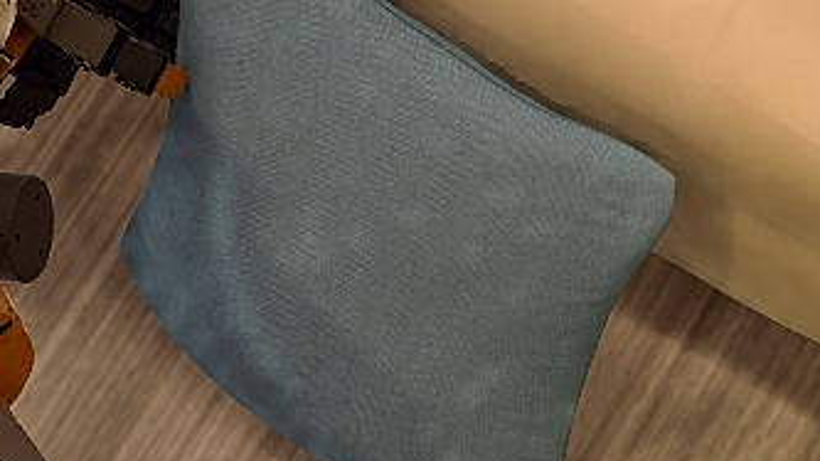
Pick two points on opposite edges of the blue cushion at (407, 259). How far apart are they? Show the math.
Real size ≈ 37.7 cm
Opposite edges: (158, 155), (600, 339)
Apparent size = √((600 − 158)² + (339 − 155)²) = 479 px
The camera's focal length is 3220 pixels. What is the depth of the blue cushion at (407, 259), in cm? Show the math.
Distance = focal length × real size / apparent size = 3220 × 37.7 / 479 = 253.4 cm
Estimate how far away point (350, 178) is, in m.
2.443
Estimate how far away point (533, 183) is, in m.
2.412
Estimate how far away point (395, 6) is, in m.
2.500
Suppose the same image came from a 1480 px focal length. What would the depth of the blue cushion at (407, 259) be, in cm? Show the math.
Distance = focal length × real size / apparent size = 1480 × 37.7 / 479 = 116.5 cm
